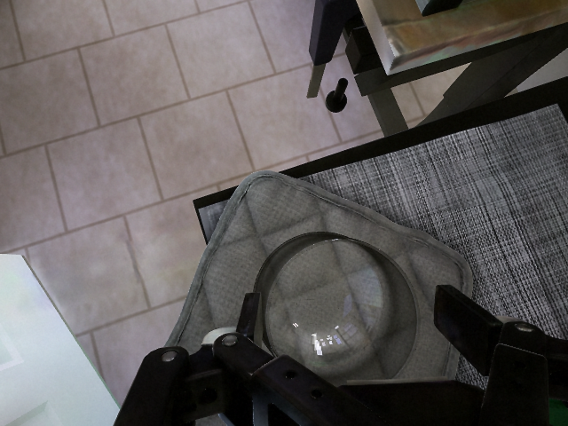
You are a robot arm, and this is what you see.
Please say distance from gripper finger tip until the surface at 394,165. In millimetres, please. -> 154
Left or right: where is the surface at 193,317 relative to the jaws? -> left
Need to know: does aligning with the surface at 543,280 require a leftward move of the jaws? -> no
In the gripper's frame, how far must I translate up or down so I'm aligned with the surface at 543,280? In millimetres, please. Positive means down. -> 31
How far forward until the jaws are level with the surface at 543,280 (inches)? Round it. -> 3
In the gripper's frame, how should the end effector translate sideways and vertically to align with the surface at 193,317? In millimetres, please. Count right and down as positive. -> -97, 50
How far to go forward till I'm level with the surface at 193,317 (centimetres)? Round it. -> 7
